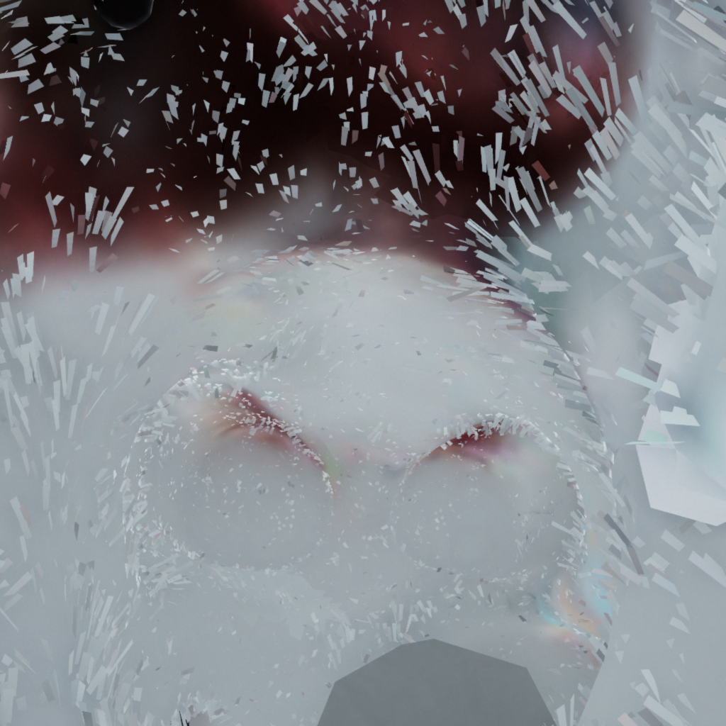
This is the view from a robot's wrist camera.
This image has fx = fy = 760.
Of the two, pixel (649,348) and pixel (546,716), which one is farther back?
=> Pixel (546,716)
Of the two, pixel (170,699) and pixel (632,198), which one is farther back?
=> Pixel (170,699)
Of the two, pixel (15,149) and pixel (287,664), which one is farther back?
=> Pixel (287,664)
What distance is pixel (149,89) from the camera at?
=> 8.2 centimetres
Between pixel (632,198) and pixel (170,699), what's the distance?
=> 9.7 centimetres
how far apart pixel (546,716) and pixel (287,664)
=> 5.4 centimetres
